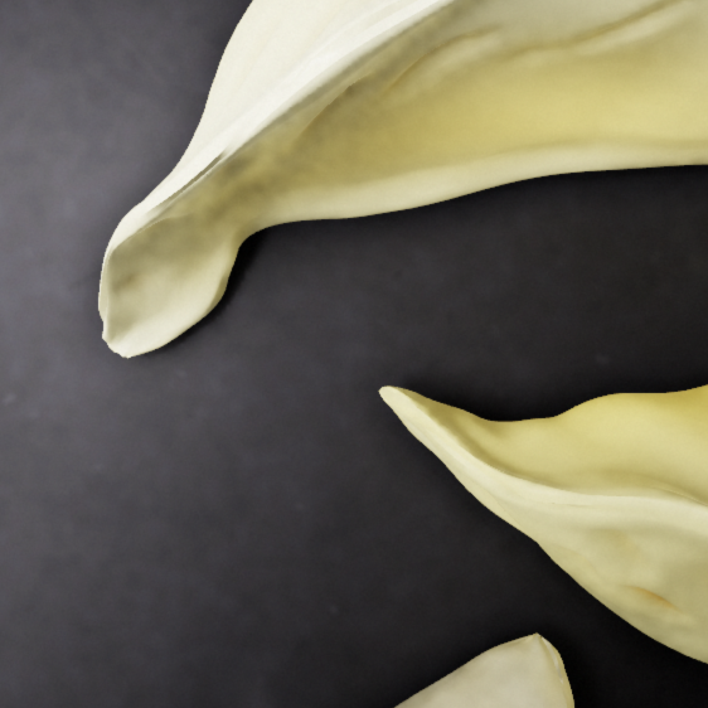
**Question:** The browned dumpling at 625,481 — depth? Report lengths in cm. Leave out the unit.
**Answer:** 6.3

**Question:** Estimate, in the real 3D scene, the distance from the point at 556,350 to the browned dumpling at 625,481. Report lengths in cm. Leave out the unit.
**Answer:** 2.7

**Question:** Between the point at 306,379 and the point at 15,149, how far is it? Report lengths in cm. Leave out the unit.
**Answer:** 3.6

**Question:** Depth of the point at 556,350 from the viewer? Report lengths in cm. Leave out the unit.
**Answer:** 8.8

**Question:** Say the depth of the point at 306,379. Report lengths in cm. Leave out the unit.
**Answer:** 8.8

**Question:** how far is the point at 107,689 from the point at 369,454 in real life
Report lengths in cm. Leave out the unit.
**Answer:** 3.4

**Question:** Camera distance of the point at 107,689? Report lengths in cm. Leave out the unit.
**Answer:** 8.8

